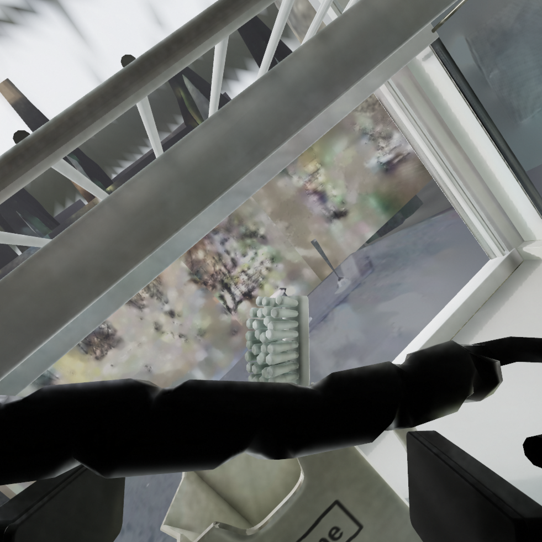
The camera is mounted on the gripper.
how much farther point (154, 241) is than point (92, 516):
5.2 cm
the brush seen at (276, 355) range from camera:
18.4 cm
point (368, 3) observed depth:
13.4 cm
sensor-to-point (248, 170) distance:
12.5 cm
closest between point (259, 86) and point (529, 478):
point (259, 86)
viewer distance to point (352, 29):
13.3 cm
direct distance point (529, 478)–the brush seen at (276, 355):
23.5 cm
